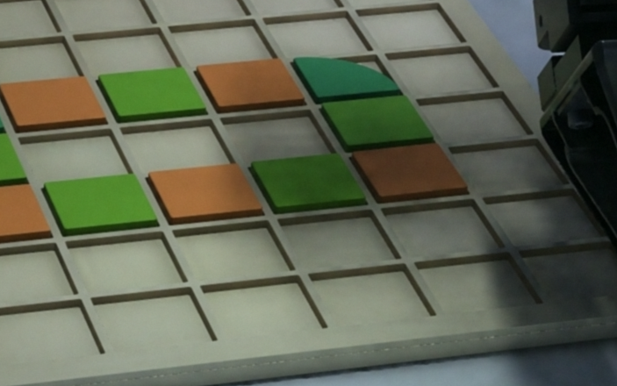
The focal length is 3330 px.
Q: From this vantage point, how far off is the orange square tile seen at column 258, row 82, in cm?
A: 96.3
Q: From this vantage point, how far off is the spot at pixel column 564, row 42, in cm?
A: 82.0
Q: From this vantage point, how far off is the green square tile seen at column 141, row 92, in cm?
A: 95.4
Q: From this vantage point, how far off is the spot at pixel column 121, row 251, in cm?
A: 88.4
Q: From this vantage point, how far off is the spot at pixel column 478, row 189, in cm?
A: 92.4
